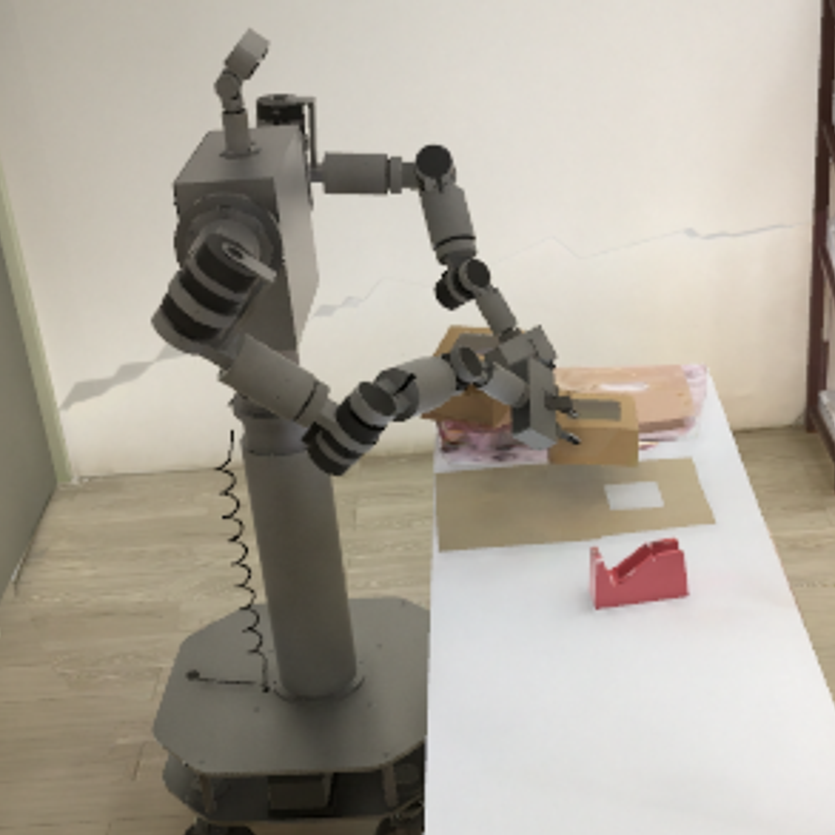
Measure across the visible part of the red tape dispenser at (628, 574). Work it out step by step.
Actual size ≈ 15.9 cm
Edge pixels: (590, 579), (686, 567)
Apparent size = √((686 − 590)² + (579 − 567)²) = 97 px
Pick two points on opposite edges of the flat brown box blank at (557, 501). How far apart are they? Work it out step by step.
Actual size ≈ 49.6 cm
Edge pixels: (436, 511), (703, 491)
Apparent size = √((703 − 436)² + (511 − 491)²) = 268 px
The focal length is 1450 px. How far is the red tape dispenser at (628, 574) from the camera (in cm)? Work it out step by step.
Distance from the camera = focal length × actual size ÷ apparent size = 1450 × 15.9 ÷ 97 = 237.7 cm
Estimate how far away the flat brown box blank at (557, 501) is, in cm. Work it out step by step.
Distance from the camera = focal length × actual size ÷ apparent size = 1450 × 49.6 ÷ 268 = 268.4 cm
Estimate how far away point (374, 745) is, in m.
2.741
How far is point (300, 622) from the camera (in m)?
2.788
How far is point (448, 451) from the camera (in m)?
2.893
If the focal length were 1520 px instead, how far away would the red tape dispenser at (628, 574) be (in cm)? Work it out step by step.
Distance from the camera = focal length × actual size ÷ apparent size = 1520 × 15.9 ÷ 97 = 249.2 cm
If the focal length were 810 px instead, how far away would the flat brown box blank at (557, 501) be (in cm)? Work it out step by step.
Distance from the camera = focal length × actual size ÷ apparent size = 810 × 49.6 ÷ 268 = 149.9 cm
